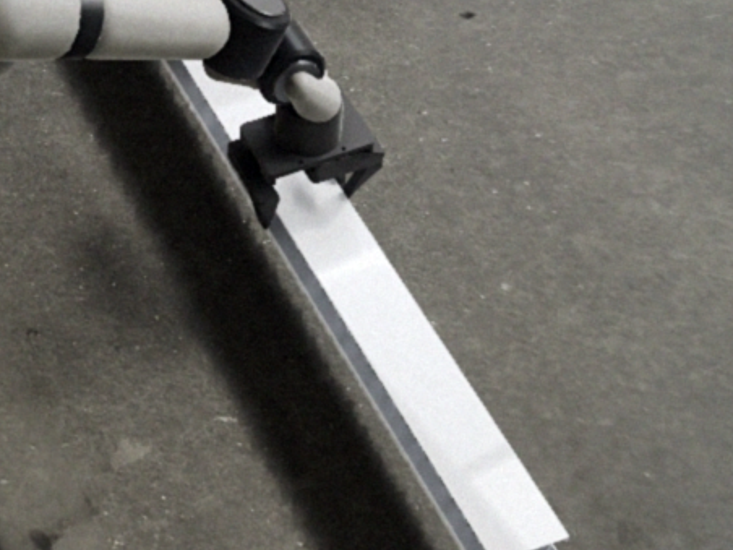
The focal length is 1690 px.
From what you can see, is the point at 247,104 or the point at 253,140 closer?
the point at 253,140

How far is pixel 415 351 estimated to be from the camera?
1411mm

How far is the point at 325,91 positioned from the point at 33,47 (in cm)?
28.6

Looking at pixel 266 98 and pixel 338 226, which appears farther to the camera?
pixel 338 226

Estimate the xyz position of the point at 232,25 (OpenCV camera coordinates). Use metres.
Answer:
(-0.101, -0.189, 1.276)

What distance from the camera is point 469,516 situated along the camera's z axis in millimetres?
1307

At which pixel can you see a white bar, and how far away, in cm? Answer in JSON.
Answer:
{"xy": [357, 302], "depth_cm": 143.4}

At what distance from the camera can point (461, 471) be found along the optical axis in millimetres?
1335

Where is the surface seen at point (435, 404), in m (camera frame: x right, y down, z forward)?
(0.056, 0.106, 1.376)

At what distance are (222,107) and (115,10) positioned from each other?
37.5 cm

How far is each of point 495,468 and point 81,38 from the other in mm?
470

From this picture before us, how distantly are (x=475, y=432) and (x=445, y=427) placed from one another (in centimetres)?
2.6

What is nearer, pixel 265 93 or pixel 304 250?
pixel 265 93

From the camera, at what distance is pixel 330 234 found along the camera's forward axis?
1.482m

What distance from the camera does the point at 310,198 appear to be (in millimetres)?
1507

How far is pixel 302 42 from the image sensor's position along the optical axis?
4.383ft

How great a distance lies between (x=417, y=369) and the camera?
1398 mm

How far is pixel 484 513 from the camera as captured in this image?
1.312 m
